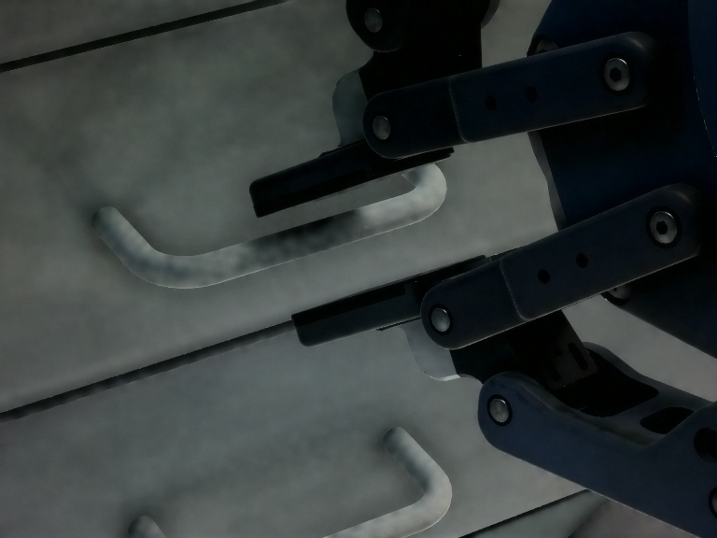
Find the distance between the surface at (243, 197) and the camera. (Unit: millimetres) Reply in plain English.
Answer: In camera coordinates, the surface at (243, 197) has a depth of 436 millimetres.
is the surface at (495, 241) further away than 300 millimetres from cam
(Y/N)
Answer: Y.
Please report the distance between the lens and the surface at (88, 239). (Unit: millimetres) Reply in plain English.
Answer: Relative to the camera, the surface at (88, 239) sits at a depth of 422 millimetres.
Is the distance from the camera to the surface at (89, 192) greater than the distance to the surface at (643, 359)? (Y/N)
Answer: N.
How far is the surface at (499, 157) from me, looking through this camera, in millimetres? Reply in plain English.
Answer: The surface at (499, 157) has a depth from the camera of 467 millimetres.
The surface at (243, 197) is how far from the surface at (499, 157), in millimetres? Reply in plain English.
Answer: In the real scene, the surface at (499, 157) and the surface at (243, 197) are separated by 63 millimetres, point to point.
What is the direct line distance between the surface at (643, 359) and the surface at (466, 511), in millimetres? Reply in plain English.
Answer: From the surface at (643, 359) to the surface at (466, 511) it is 57 millimetres.
